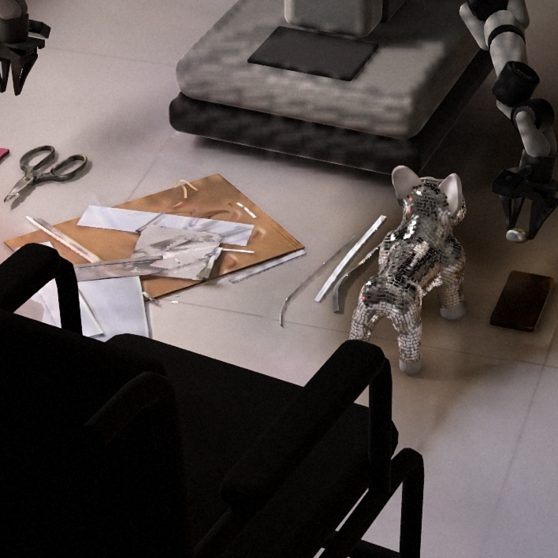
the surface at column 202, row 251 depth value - 3.4 m
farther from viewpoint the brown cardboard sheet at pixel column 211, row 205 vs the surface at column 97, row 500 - the brown cardboard sheet at pixel column 211, row 205
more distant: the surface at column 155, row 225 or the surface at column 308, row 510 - the surface at column 155, row 225
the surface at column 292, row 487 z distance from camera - 2.1 m
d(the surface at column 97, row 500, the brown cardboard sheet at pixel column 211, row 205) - 1.8 m
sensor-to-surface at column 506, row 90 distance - 3.3 m
